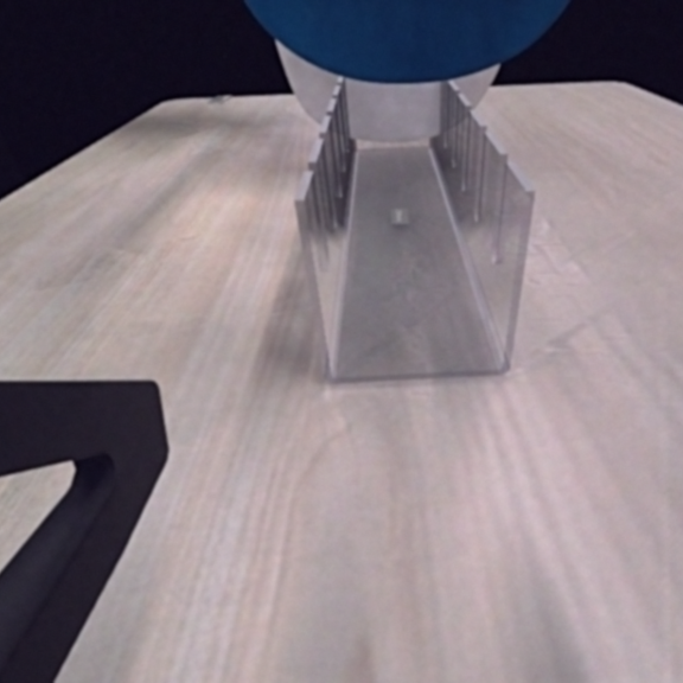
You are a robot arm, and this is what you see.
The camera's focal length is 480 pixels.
Pixel (419,102) is located 29 cm from the end effector's fingertips.
The side-to-side move that centers the gripper on the clear slotted rack at (393,269) is 1 cm to the left.
Straight-line range from the fingertips to pixel (251,1): 18 cm.
